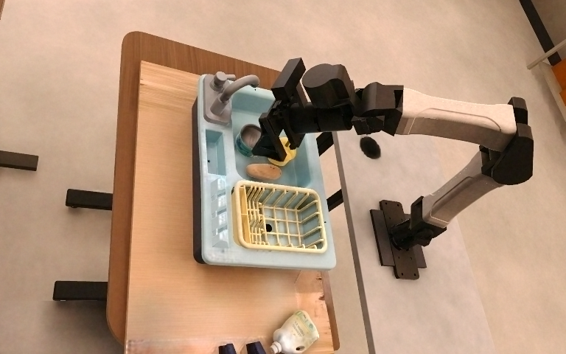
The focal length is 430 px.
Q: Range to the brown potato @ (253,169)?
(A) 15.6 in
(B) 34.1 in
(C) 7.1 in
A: B
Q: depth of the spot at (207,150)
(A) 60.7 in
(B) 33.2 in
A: B
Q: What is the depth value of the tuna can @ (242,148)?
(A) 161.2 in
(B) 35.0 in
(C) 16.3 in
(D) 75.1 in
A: B
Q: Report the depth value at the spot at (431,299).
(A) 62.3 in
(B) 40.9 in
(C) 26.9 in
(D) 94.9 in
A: B
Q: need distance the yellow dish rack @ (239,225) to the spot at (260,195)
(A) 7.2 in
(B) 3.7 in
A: B
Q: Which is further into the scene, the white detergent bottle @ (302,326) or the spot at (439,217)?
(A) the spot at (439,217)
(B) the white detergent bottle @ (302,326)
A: A
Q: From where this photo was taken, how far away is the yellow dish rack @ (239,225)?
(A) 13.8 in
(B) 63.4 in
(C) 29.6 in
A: C
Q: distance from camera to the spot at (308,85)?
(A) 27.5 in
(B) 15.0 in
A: A
